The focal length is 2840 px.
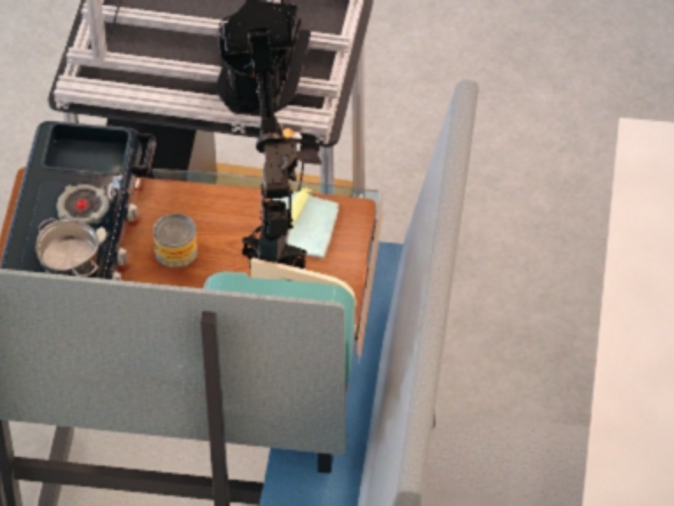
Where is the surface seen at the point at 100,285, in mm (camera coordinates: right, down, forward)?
(-343, 47, 4133)

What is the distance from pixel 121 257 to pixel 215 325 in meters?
0.36

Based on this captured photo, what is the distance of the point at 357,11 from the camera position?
4.84 m

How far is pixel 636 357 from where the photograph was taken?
430.9cm

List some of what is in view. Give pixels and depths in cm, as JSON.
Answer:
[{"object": "silver metal container", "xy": [55, 252], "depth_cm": 441.4}, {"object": "light teal cloth", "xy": [316, 213], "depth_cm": 452.4}]

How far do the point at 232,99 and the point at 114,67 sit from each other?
23.0 centimetres

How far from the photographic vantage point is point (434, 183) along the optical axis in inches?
173.86

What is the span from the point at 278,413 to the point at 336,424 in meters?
0.09

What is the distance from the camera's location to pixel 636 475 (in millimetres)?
4172

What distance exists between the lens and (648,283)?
4.40 m

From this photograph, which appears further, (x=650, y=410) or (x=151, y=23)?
(x=151, y=23)

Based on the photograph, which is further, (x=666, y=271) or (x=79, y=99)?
(x=79, y=99)

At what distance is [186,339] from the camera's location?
13.801 feet

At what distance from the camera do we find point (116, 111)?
4727 millimetres

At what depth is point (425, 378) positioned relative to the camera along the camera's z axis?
405.7 centimetres

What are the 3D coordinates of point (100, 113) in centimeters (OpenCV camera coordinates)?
(-39.2, -23.2, 472.5)

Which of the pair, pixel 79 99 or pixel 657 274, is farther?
pixel 79 99

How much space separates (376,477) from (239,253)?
0.45 metres
